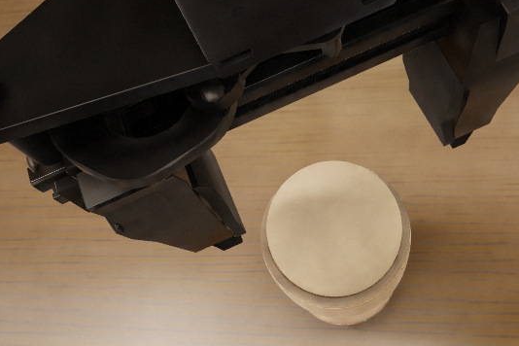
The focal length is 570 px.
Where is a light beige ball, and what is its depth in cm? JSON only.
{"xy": [358, 219], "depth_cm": 15.6}
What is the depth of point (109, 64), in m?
0.079
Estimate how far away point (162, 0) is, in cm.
8.2
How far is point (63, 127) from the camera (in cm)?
8.7
